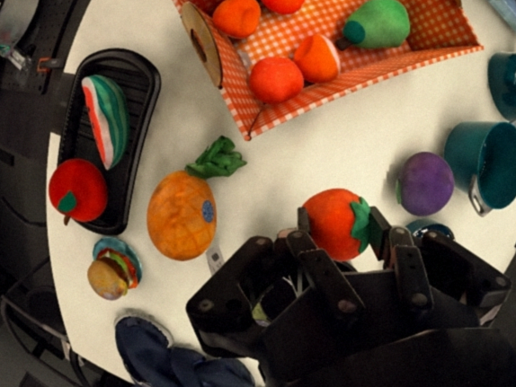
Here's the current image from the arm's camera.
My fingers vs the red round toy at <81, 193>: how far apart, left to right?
Left by 28.1 centimeters
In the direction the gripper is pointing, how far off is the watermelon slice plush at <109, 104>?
About 8.2 centimeters
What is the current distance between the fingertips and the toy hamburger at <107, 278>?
About 31.0 centimeters
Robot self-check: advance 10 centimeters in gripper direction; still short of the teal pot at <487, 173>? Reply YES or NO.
YES
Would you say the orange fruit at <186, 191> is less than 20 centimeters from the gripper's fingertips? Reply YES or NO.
YES
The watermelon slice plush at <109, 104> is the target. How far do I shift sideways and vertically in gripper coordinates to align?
Left by 24.2 centimeters, up by 9.9 centimeters
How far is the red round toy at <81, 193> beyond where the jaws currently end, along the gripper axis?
About 4.7 centimeters
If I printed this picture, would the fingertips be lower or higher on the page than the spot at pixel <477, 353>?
Higher
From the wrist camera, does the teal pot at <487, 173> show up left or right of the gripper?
Right
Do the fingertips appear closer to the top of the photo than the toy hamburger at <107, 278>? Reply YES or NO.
YES
